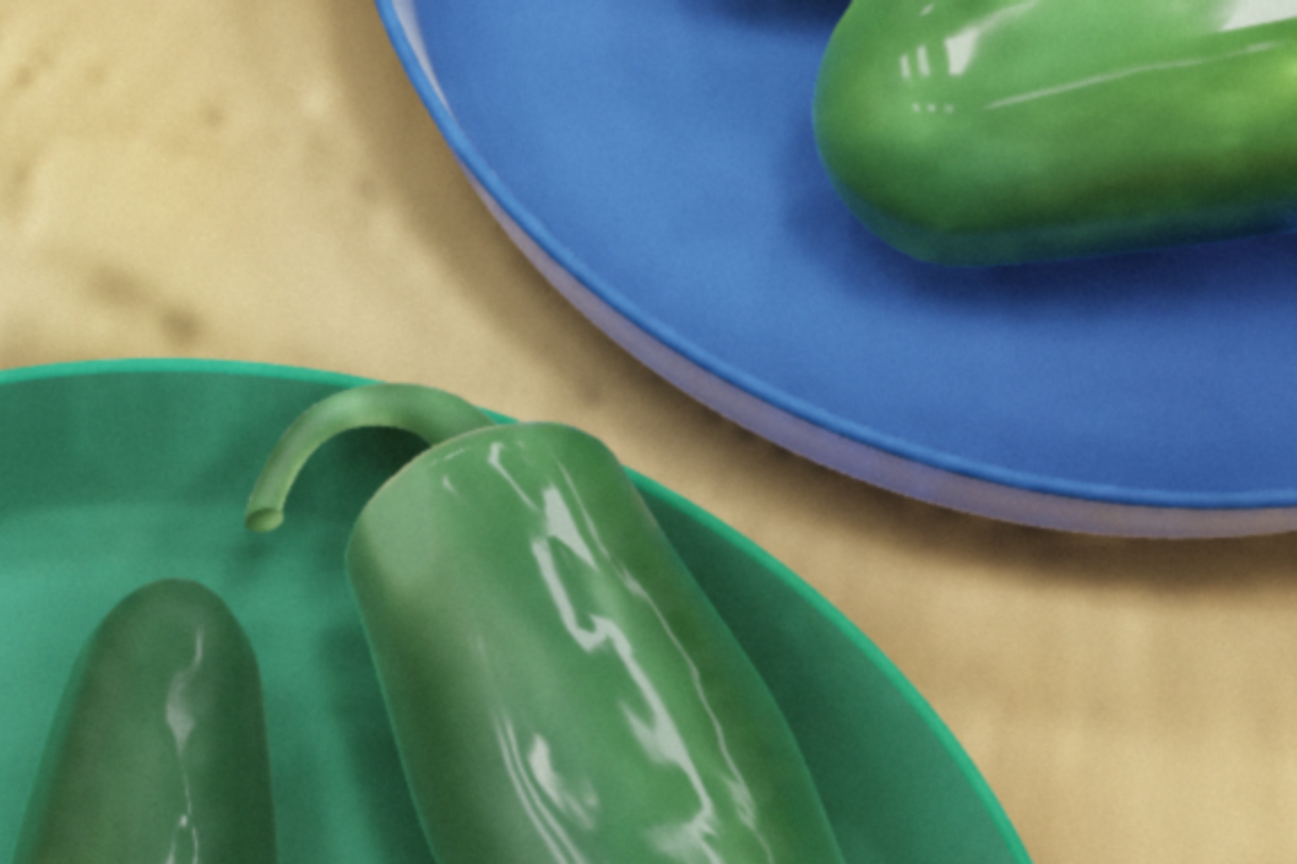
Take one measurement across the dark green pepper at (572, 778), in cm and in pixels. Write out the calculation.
True size ≈ 3.9 cm
Edge pixels: (433, 853), (761, 679)
Size in the image = √((761 − 433)² + (853 − 679)²) = 371 px
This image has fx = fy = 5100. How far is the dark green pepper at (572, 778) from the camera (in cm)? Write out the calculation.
Depth = focal length × true size / size in the image = 5100 × 3.9 / 371 = 53.6 cm
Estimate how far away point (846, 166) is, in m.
0.59
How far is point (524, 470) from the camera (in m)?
0.54
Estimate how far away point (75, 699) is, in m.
0.53
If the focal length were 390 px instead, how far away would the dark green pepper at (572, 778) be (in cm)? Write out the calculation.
Depth = focal length × true size / size in the image = 390 × 3.9 / 371 = 4.1 cm
